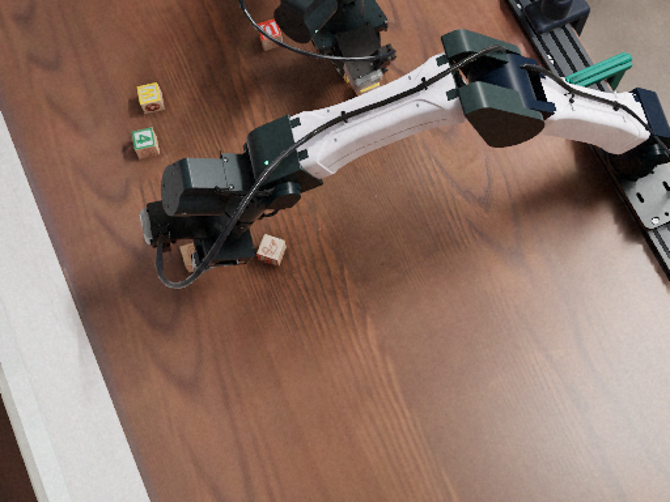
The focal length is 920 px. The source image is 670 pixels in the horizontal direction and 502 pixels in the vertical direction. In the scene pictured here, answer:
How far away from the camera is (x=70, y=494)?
2.667 feet

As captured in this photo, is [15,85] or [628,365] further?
[15,85]

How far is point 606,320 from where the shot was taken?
47.78 inches

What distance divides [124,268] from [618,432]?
683 mm

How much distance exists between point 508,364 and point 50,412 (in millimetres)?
595

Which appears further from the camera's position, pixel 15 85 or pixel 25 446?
pixel 15 85

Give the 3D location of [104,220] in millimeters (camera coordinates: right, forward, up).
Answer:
(-320, 1275, 43)

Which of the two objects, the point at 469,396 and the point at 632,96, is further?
the point at 469,396

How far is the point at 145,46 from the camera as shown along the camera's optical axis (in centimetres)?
135.9

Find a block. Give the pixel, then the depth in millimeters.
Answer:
[140, 140], 1279 millimeters

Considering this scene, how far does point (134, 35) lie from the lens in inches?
53.76

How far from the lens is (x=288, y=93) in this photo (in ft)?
4.36

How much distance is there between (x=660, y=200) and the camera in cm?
122.6

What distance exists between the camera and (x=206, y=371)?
3.952 feet

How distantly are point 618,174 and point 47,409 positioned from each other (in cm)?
79.0

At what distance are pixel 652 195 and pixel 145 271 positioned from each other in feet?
2.26

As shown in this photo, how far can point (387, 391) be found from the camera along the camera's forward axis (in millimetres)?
1191

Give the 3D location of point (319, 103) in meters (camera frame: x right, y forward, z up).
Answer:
(-0.022, 1.323, 0.212)
